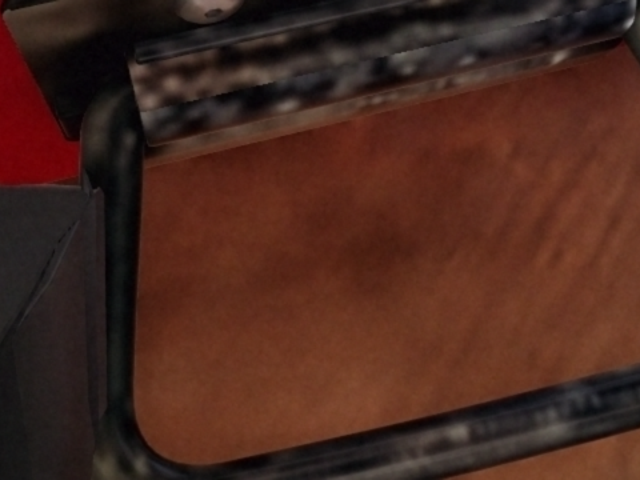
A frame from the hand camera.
Question: If you measured straight from point (523, 239) to point (283, 154) with a ruler, what would you get in centimeters? Format: JSON
Answer: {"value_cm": 4.4}

Question: what depth is point (438, 147) at
(in centimeters) Format: JSON
Answer: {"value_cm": 17.7}

Question: Is point (404, 446) nearer to the camera than point (635, 466), or the other way round? Format: JSON
Answer: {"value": "point (404, 446)"}

Question: For this image, determine the depth of point (343, 118). (in centimeters) Format: JSON
Answer: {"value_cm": 14.3}

Question: Camera distance of point (283, 154) in centimeters? Format: JSON
Answer: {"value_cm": 17.5}

Question: Let me know whether point (523, 239) is farther from the camera than 30 cm. Format: JSON
Answer: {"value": false}

Question: Is point (491, 236) in excess of 40 cm from the lens? Format: JSON
Answer: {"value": false}

